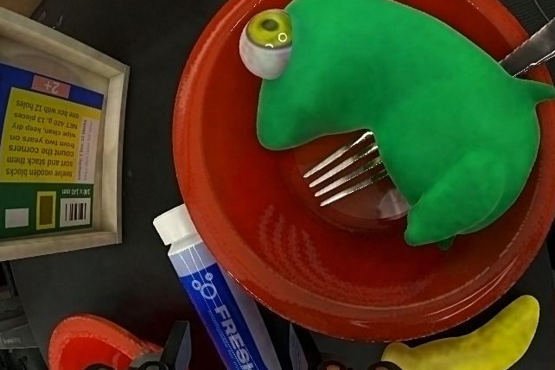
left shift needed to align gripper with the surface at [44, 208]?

yes

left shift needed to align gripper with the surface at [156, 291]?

yes

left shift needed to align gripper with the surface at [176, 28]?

yes

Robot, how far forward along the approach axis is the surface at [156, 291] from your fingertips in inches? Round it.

around 2 inches

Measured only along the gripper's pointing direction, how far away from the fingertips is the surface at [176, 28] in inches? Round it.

around 3 inches

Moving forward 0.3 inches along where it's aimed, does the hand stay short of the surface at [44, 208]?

yes

